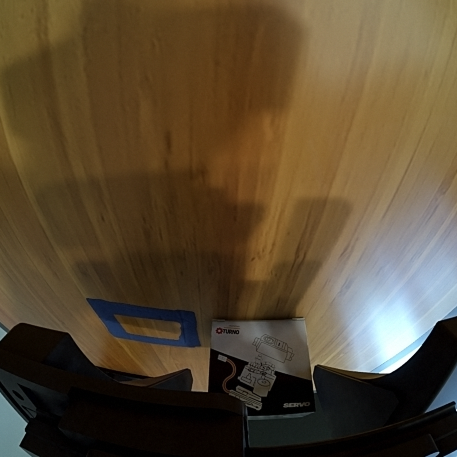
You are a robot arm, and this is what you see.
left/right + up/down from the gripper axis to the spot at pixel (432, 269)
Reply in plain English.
The sideways and vertical offset from the gripper's axis to the spot at pixel (432, 269) is 10.9 cm right and 6.3 cm up.

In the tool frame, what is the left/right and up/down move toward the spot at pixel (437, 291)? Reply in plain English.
Aligning the claw with the spot at pixel (437, 291) in gripper coordinates takes 13.3 cm right and 3.8 cm up.

